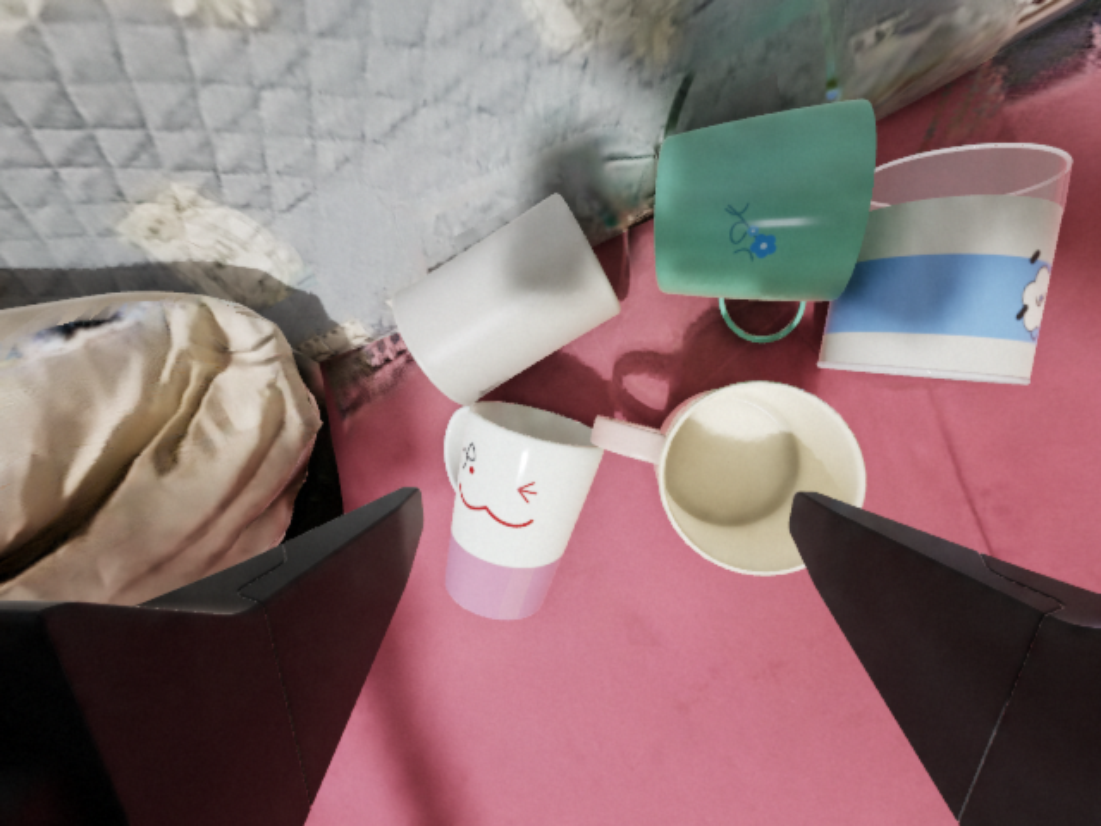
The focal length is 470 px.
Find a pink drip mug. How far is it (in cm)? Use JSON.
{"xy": [713, 455], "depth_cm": 28.2}
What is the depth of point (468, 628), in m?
0.328
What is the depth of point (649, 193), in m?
0.272
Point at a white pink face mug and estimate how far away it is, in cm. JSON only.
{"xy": [530, 453], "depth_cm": 23.0}
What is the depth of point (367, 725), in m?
0.355
